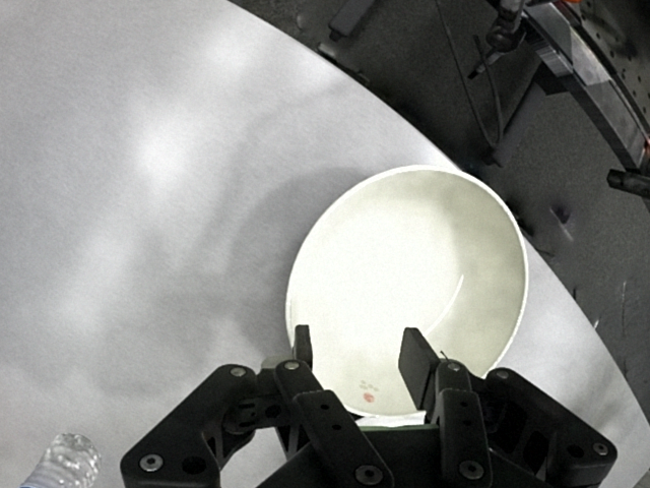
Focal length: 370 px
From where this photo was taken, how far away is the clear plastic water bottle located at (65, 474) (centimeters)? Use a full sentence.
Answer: In camera coordinates, the clear plastic water bottle located at (65, 474) has a depth of 24.1 centimeters.
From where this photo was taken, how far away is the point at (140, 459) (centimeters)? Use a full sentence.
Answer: In camera coordinates, the point at (140, 459) has a depth of 6.8 centimeters.
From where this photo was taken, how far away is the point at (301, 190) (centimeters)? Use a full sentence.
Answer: In camera coordinates, the point at (301, 190) has a depth of 28.6 centimeters.
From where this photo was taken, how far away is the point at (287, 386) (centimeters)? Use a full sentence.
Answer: In camera coordinates, the point at (287, 386) has a depth of 10.8 centimeters.
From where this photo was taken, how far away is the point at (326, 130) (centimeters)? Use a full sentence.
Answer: In camera coordinates, the point at (326, 130) has a depth of 27.9 centimeters.
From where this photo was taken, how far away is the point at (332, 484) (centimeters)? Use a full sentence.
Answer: In camera coordinates, the point at (332, 484) has a depth of 7.2 centimeters.
